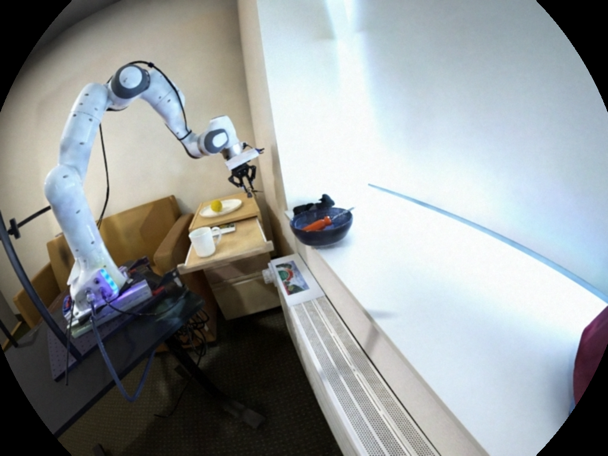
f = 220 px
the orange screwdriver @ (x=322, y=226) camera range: 63.9 centimetres
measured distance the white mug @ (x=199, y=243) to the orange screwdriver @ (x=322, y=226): 47.7 centimetres
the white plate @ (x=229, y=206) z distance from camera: 129.6 centimetres
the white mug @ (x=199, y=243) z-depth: 78.4 centimetres
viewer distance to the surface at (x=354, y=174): 99.1 centimetres
